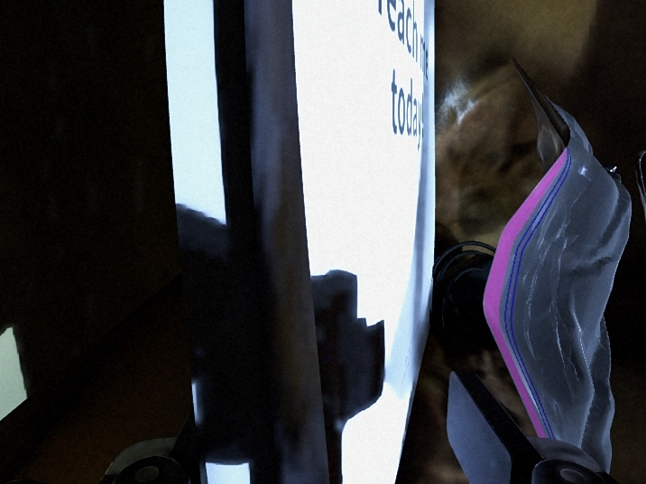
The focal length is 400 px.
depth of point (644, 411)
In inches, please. 9.8 inches
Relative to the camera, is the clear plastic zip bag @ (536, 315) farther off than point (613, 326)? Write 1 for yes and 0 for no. 0
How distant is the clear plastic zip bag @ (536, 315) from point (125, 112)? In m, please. 0.206 metres
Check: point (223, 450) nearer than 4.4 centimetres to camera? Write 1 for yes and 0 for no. 0
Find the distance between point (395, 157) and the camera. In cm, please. 13.3 centimetres
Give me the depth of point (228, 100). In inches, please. 2.7 inches
